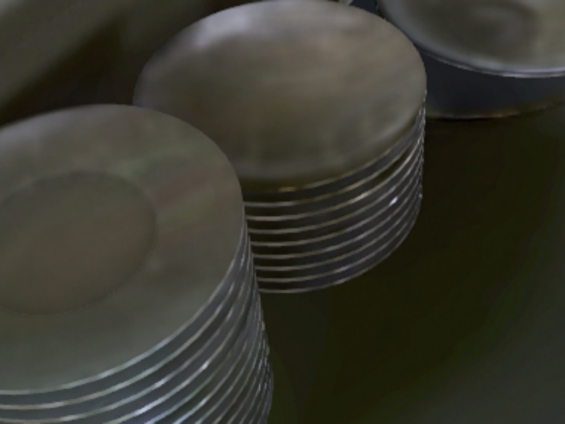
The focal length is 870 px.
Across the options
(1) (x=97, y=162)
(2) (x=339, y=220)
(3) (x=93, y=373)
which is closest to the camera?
(3) (x=93, y=373)

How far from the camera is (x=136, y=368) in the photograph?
273 millimetres

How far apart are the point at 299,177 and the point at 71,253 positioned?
10.6 cm

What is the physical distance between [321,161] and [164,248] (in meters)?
0.102

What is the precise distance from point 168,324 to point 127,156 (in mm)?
86

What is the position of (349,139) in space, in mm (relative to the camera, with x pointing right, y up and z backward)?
(30, 33, -390)

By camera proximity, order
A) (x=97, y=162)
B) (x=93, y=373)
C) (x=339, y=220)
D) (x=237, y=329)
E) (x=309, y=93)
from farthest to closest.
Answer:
(x=309, y=93), (x=339, y=220), (x=97, y=162), (x=237, y=329), (x=93, y=373)

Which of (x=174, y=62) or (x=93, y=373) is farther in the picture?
(x=174, y=62)

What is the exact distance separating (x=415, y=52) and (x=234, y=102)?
0.090m

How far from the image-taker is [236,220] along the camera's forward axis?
0.300 meters

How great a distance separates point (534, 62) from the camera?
51.3cm

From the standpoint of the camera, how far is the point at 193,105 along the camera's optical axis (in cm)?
41.9

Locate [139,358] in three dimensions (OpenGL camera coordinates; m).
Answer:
(-0.044, -0.045, -0.267)

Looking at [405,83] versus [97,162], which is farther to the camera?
[405,83]

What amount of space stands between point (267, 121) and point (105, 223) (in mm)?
121

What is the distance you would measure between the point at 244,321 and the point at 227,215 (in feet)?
0.134

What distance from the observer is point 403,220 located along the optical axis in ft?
1.394

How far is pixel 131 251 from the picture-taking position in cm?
30.4

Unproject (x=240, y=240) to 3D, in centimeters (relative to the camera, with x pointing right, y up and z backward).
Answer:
(-1.4, -1.0, -29.5)

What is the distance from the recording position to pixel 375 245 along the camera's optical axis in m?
0.416

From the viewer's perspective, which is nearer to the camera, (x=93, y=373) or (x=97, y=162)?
(x=93, y=373)

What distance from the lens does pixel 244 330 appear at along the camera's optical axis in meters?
0.323

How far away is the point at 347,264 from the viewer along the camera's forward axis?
1.343 ft
